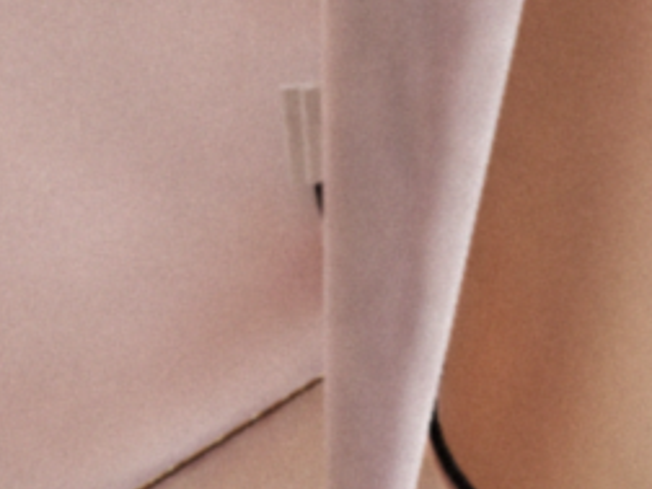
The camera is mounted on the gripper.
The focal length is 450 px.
Q1. For this image, determine the depth of the spot at pixel 580,451.
(1) 0.674 m
(2) 0.143 m
(3) 0.311 m
A1. (3) 0.311 m

Q2. Can you tell how far the spot at pixel 461,29 is from the camera?
(1) 0.027 m
(2) 0.045 m
A2. (2) 0.045 m

Q3. Camera distance of the spot at pixel 513,451?
(1) 0.364 m
(2) 0.233 m
A3. (1) 0.364 m

Q4. camera distance: the spot at pixel 614,27 less than the spot at pixel 296,182?
(1) No
(2) Yes
A4. (2) Yes

Q5. Is the camera more than 0.1 m away from the spot at pixel 570,469?
(1) No
(2) Yes
A5. (2) Yes

Q6. Estimate the camera's range to the spot at pixel 635,102.
(1) 0.349 m
(2) 0.140 m
(3) 0.221 m
(4) 0.088 m
A6. (3) 0.221 m

